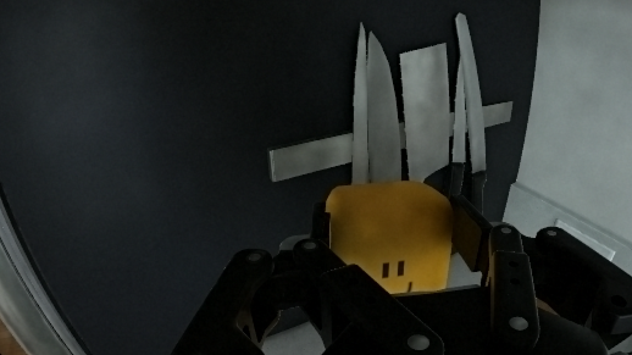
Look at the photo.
Query: How close are the fingertips to the cleaver at (419, 101), distance-wise?
[1] 2.6 cm
[2] 25.6 cm
[3] 5.6 cm
[4] 12.0 cm
Result: [2] 25.6 cm
Query: If the gripper moves 40 cm in the direction it points, is it still short of the kitchen knife at (360, 64), or not?
[1] No
[2] Yes
Result: [1] No
Query: in gripper frame, up/down to the kitchen knife at (360, 64)?
[1] down by 6.8 cm
[2] up by 6.8 cm
Result: [2] up by 6.8 cm
